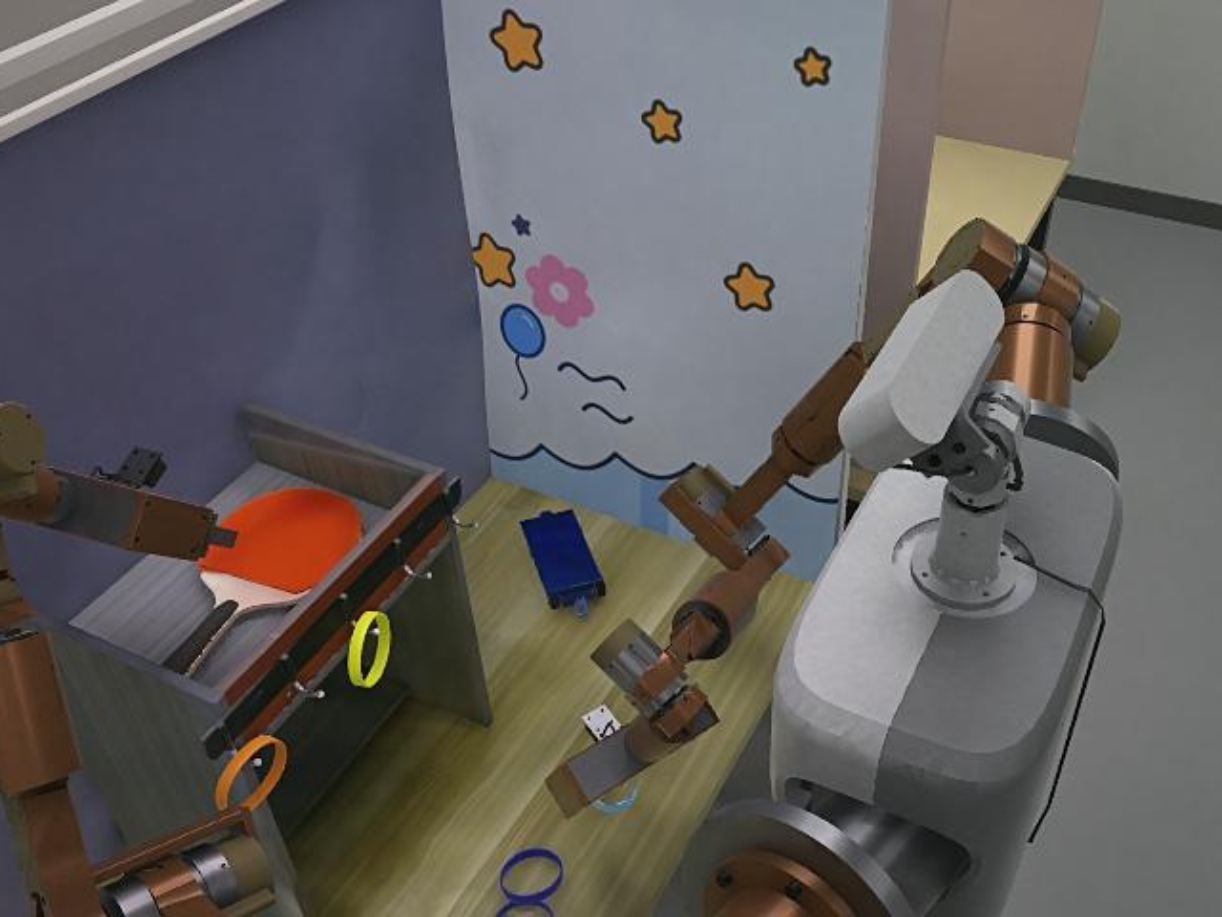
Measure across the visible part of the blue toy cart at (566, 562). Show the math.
Physical size ≈ 7.5 cm
Edge pixels: (538, 573), (591, 553)
Size in the image = sqrt((591 - 538)^2 + (573 - 553)^2) = 57 px
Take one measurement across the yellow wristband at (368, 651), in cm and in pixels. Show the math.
Physical size ≈ 7.4 cm
Edge pixels: (364, 686), (374, 611)
Size in the image = sqrt((374 - 364)^2 + (686 - 611)^2) = 76 px
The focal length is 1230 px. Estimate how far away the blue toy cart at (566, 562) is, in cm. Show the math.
Distance from the camera = focal length * physical size / size in the image = 1230 * 7.5 / 57 = 161.8 cm
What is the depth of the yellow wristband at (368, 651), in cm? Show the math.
Distance from the camera = focal length * physical size / size in the image = 1230 * 7.4 / 76 = 119.8 cm
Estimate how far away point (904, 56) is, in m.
1.399
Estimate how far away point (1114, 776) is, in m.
2.262
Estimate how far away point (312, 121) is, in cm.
125.8
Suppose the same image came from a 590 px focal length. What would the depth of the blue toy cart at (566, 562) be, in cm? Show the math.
Distance from the camera = focal length * physical size / size in the image = 590 * 7.5 / 57 = 77.6 cm
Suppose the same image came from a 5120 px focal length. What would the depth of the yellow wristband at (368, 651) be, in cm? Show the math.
Distance from the camera = focal length * physical size / size in the image = 5120 * 7.4 / 76 = 498.5 cm
